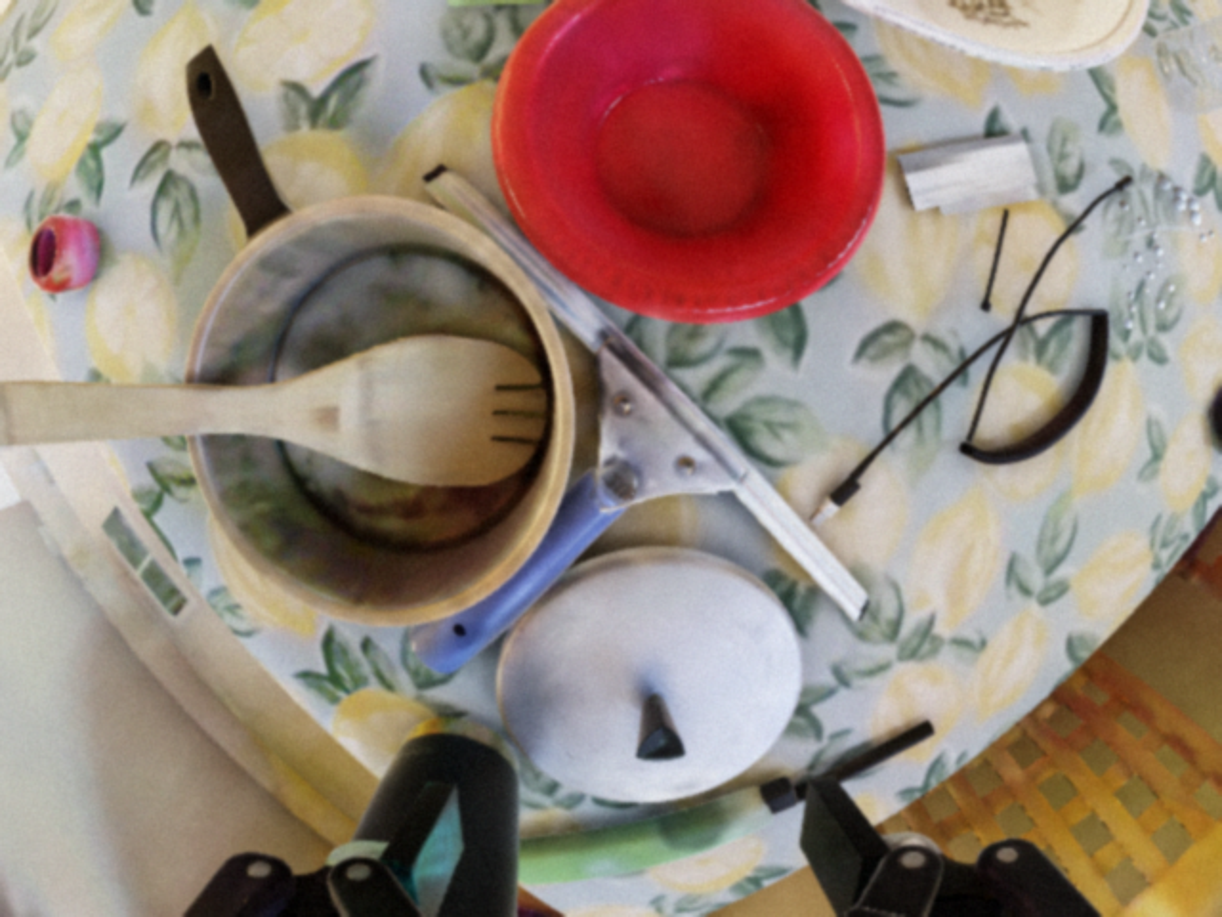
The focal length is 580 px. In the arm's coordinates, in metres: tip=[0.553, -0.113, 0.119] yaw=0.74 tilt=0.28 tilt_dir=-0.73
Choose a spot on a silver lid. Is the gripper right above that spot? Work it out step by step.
Silver lid: pixel (587, 661)
Spot straight below the gripper: (614, 592)
Offset right in the image ~ -0.013 m
Offset up in the image ~ -0.036 m
Image right, in the arm's axes = (cos(yaw), sin(yaw)) = (cos(0.74), sin(0.74)) = (0.738, 0.674)
Image up, in the arm's axes = (-sin(yaw), cos(yaw)) = (-0.674, 0.738)
Move = offset right * image right + offset up * image up = -0.013 * (0.738, 0.674) + (-0.036) * (-0.674, 0.738) = (0.015, -0.035) m
Target = tip + move = (0.553, -0.113) + (0.015, -0.035) = (0.568, -0.148) m
Distance to move = sqrt(0.015**2 + (-0.035)**2) = 0.038 m
Lined up (within 0.02 m)? 0.038 >= 0.02, so no
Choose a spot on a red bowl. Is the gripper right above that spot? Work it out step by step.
Red bowl: pixel (751, 119)
Spot straight below the gripper: (614, 592)
Offset right in the image ~ 0.063 m
Offset up in the image ~ 0.213 m
Image right, in the arm's axes = (cos(yaw), sin(yaw)) = (cos(0.74), sin(0.74)) = (0.738, 0.674)
Image up, in the arm's axes = (-sin(yaw), cos(yaw)) = (-0.674, 0.738)
Move = offset right * image right + offset up * image up = 0.063 * (0.738, 0.674) + 0.213 * (-0.674, 0.738) = (-0.097, 0.200) m
Target = tip + move = (0.553, -0.113) + (-0.097, 0.200) = (0.456, 0.087) m
Distance to move = sqrt((-0.097)**2 + 0.200**2) = 0.222 m
Lined up (within 0.02 m)? 0.222 >= 0.02, so no
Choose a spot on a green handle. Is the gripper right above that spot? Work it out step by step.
Green handle: pixel (728, 818)
Spot straight below the gripper: (614, 592)
Offset right in the image ~ 0.069 m
Offset up in the image ~ -0.160 m
Image right, in the arm's axes = (cos(yaw), sin(yaw)) = (cos(0.74), sin(0.74)) = (0.738, 0.674)
Image up, in the arm's axes = (-sin(yaw), cos(yaw)) = (-0.674, 0.738)
Move = offset right * image right + offset up * image up = 0.069 * (0.738, 0.674) + (-0.160) * (-0.674, 0.738) = (0.159, -0.072) m
Target = tip + move = (0.553, -0.113) + (0.159, -0.072) = (0.712, -0.185) m
Distance to move = sqrt(0.159**2 + (-0.072)**2) = 0.175 m
Lined up (within 0.02 m)? 0.175 >= 0.02, so no
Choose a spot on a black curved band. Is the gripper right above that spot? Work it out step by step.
Black curved band: pixel (1056, 423)
Spot straight below the gripper: (614, 592)
Offset right in the image ~ 0.246 m
Offset up in the image ~ 0.076 m
Image right, in the arm's axes = (cos(yaw), sin(yaw)) = (cos(0.74), sin(0.74)) = (0.738, 0.674)
Image up, in the arm's axes = (-sin(yaw), cos(yaw)) = (-0.674, 0.738)
Move = offset right * image right + offset up * image up = 0.246 * (0.738, 0.674) + 0.076 * (-0.674, 0.738) = (0.130, 0.222) m
Target = tip + move = (0.553, -0.113) + (0.130, 0.222) = (0.683, 0.109) m
Distance to move = sqrt(0.130**2 + 0.222**2) = 0.257 m
Lined up (within 0.02 m)? 0.257 >= 0.02, so no
